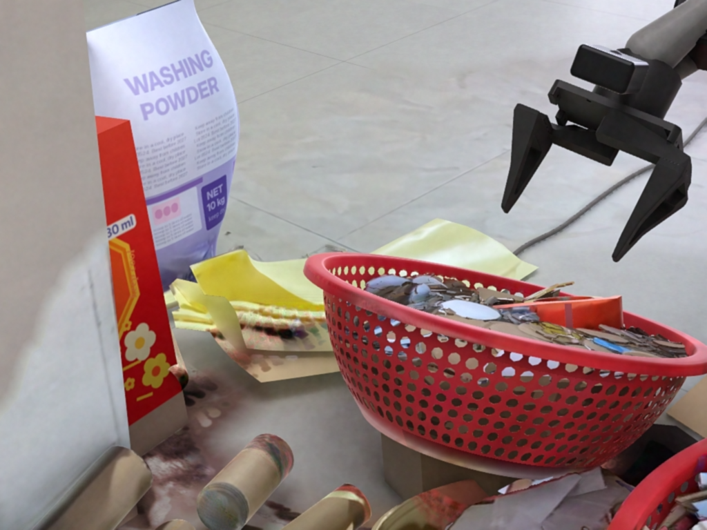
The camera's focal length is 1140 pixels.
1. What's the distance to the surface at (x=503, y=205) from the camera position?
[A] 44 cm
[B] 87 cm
[B]
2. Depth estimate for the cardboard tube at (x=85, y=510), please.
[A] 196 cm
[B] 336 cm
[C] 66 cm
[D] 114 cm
[D]
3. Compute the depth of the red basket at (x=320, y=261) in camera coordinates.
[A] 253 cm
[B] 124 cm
[B]
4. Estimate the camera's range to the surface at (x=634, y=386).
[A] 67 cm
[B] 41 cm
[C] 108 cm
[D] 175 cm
[C]
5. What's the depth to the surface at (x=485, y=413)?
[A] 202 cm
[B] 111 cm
[B]
